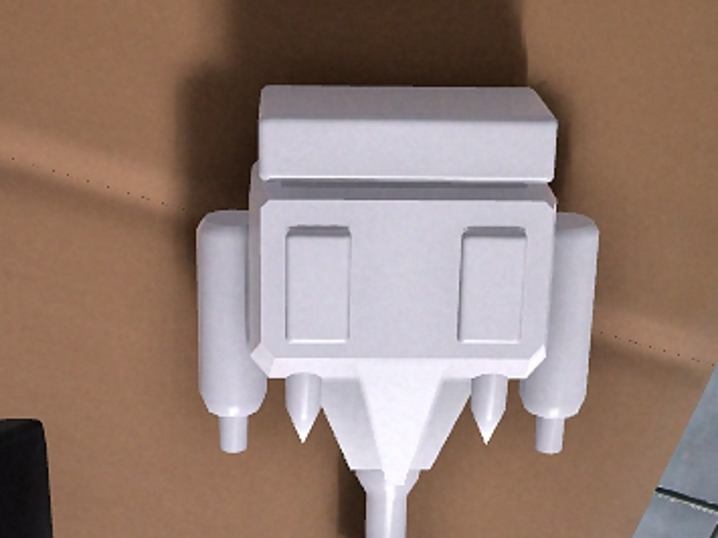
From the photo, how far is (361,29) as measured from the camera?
0.413 feet

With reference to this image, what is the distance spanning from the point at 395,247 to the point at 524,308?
0.039 feet

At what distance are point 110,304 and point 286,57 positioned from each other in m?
0.029

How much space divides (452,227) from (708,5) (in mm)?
31

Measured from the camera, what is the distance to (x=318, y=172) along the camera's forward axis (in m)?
0.115

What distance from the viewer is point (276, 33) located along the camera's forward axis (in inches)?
4.96

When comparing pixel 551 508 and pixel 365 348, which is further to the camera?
pixel 551 508

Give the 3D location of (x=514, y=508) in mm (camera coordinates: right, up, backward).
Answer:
(15, -24, -144)

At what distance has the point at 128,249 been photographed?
0.133 metres

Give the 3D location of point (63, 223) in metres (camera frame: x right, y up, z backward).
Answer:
(-0.027, 0.004, -0.132)

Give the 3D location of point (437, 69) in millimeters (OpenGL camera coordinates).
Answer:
(7, 17, -127)

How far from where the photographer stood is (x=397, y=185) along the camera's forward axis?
118 millimetres

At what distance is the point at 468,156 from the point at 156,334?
3.8cm

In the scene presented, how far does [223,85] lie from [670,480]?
10.6 cm

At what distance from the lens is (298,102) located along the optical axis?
118 mm

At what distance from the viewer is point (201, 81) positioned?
0.127 meters

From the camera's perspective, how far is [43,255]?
133mm

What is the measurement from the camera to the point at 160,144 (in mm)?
129

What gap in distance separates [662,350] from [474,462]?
0.069 ft

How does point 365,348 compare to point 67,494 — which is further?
point 67,494
